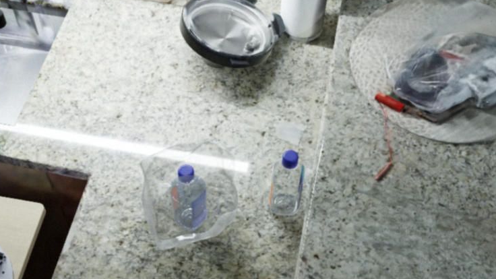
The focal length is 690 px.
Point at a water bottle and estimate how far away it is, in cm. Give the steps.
Pixel: (289, 179)
Opposite edges: (270, 185), (302, 188)
Apparent span = √((302 - 270)² + (188 - 185)²) = 32 px
Actual span ≈ 6.2 cm
Depth = focal length × actual span / apparent span = 690 × 6.2 / 32 = 133.7 cm
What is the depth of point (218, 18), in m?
1.662
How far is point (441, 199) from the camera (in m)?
1.319
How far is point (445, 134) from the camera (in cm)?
139.4
